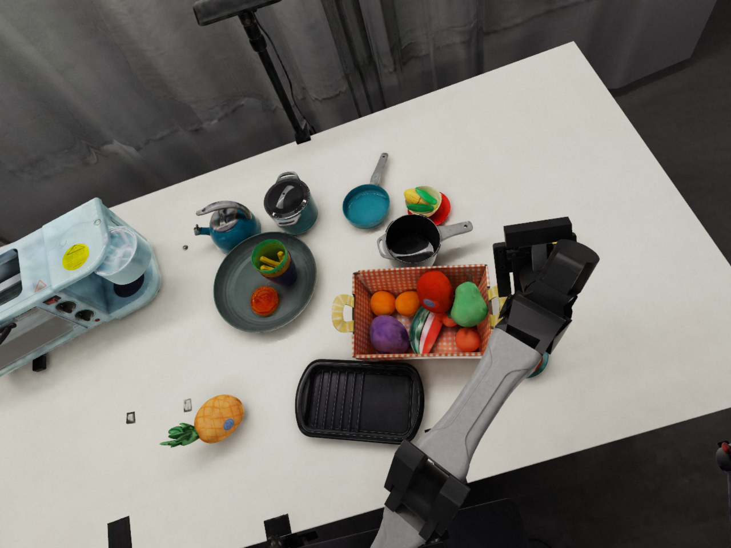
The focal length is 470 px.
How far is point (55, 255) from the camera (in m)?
1.001
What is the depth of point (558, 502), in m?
1.460
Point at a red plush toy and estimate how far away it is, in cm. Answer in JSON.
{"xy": [436, 294], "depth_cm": 89.1}
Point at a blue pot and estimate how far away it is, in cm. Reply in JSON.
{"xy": [302, 220], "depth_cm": 109.3}
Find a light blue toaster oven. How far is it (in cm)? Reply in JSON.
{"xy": [67, 257], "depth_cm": 99.1}
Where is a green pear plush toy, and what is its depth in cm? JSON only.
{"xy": [469, 294], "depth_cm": 86.5}
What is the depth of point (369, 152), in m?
1.203
